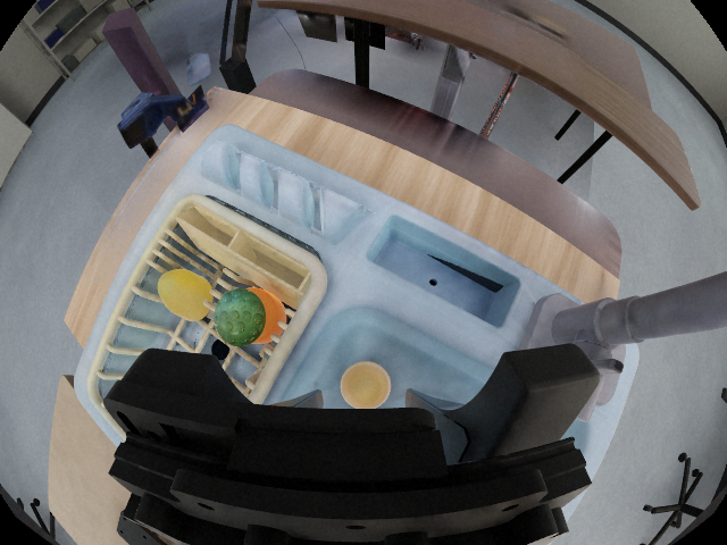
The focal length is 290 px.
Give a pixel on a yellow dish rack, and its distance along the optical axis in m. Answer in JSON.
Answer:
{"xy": [290, 275], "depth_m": 0.205}

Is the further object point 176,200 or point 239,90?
point 239,90

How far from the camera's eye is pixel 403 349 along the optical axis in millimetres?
203

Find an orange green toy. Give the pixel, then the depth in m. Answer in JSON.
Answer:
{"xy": [239, 311], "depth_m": 0.151}

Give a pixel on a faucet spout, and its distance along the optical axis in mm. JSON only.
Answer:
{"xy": [686, 316], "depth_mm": 58}

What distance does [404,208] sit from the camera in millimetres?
179

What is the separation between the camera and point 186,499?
0.03m

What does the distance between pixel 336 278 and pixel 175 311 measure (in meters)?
0.12

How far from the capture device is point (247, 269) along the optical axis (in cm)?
17.9

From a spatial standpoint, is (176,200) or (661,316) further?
(176,200)

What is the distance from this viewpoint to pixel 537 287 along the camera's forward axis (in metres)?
0.17

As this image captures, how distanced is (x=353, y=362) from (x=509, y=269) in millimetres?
126

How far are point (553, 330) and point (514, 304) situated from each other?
0.03 metres

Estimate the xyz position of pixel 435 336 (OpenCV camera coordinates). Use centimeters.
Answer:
(4.2, 3.7, 16.3)

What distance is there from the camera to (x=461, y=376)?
0.20 meters

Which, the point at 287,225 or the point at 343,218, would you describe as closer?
the point at 343,218

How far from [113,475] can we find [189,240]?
8.03 inches

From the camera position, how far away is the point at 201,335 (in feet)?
0.70

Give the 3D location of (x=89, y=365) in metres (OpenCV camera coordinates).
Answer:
(-0.219, 0.074, 0.152)

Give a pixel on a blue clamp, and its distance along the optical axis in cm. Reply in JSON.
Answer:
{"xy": [140, 132], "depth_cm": 24.6}

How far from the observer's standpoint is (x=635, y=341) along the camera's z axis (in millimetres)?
89
